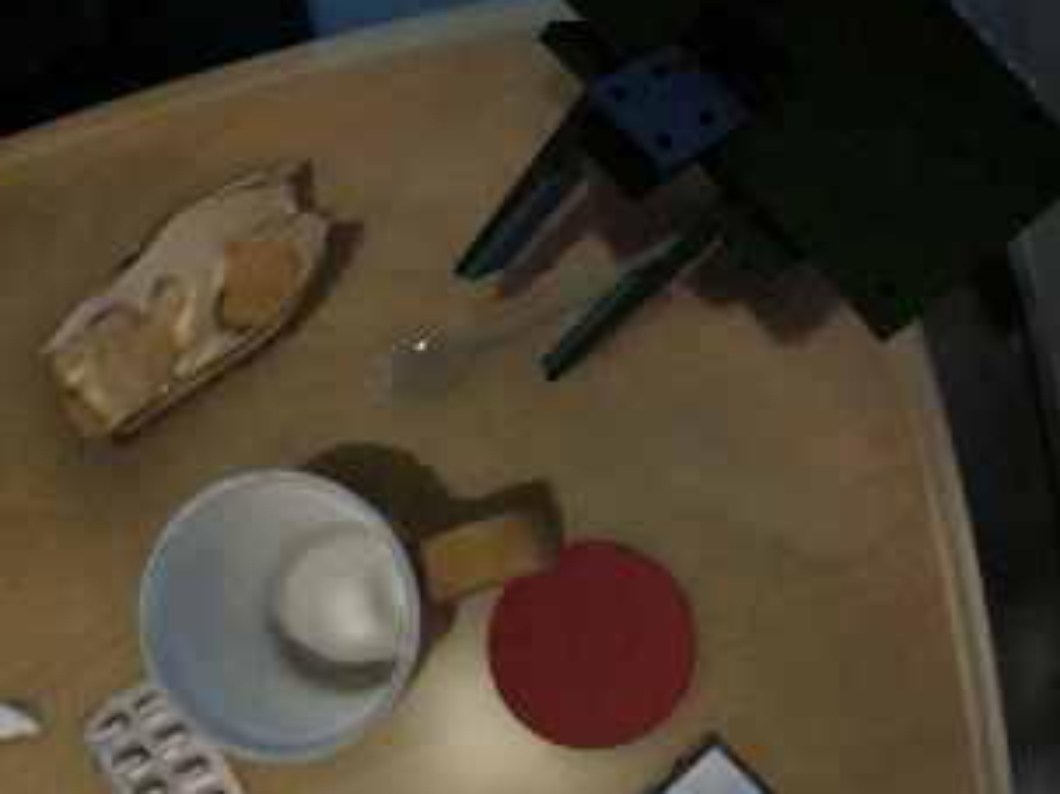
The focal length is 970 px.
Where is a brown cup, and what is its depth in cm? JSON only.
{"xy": [313, 655], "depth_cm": 40.2}
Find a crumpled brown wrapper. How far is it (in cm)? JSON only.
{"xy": [148, 334], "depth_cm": 41.7}
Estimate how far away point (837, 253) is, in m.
0.221
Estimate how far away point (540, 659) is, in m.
0.395
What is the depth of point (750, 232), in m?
0.235
